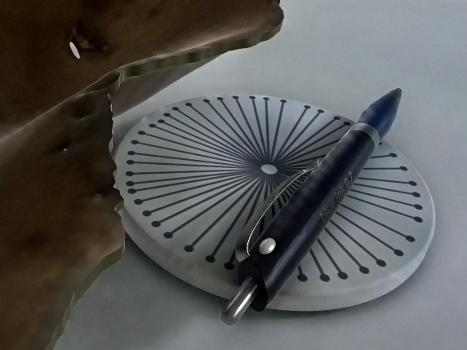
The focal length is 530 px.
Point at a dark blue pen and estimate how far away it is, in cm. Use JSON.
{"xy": [306, 216], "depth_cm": 13.7}
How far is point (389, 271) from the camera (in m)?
0.139
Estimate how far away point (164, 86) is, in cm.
17.1
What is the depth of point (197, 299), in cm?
13.8
